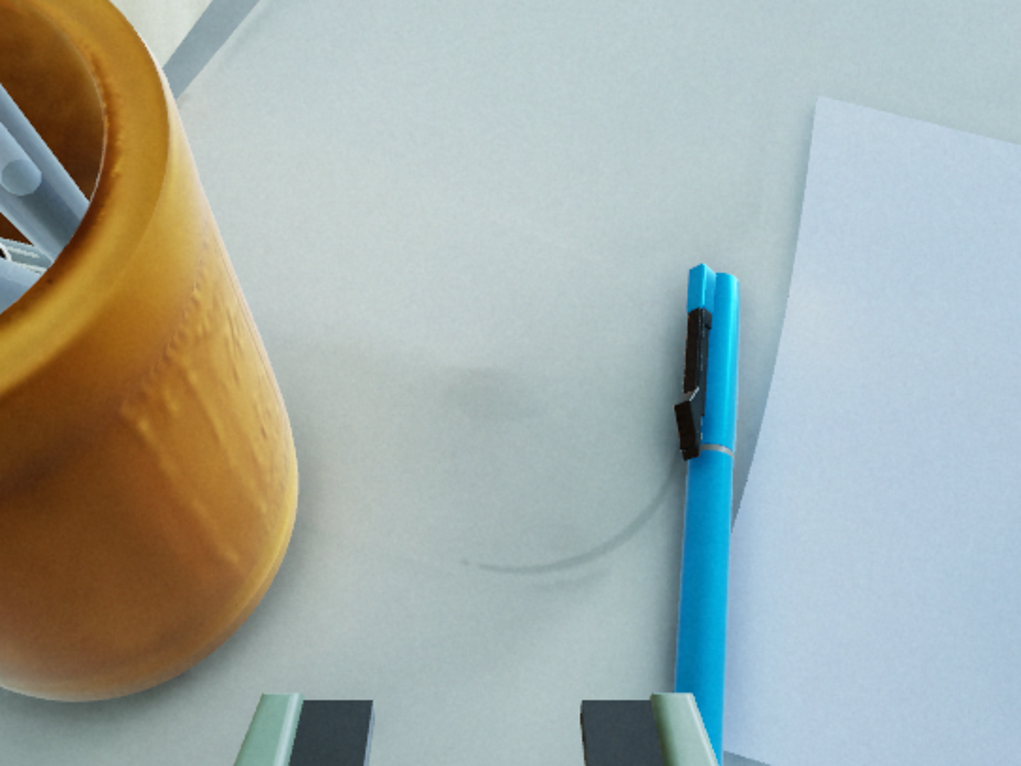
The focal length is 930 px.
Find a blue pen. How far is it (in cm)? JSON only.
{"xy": [701, 622], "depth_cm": 20.7}
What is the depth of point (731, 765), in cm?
20.4
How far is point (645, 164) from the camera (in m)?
0.28
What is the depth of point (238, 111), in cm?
28.5
